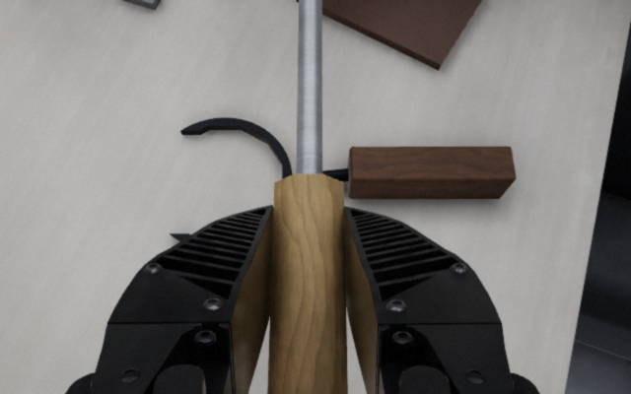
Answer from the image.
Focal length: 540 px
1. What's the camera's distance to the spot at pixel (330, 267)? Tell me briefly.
Roughly 0.142 m.
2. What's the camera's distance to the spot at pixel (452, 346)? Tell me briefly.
Roughly 0.089 m.
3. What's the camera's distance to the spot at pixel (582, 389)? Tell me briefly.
Roughly 0.829 m.
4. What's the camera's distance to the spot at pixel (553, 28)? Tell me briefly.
Roughly 0.332 m.
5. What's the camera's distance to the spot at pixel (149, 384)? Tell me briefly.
Roughly 0.080 m.
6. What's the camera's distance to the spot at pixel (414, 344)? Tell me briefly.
Roughly 0.095 m.
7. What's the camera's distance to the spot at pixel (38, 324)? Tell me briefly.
Around 0.264 m.
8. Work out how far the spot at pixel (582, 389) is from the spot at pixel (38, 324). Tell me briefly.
~0.819 m
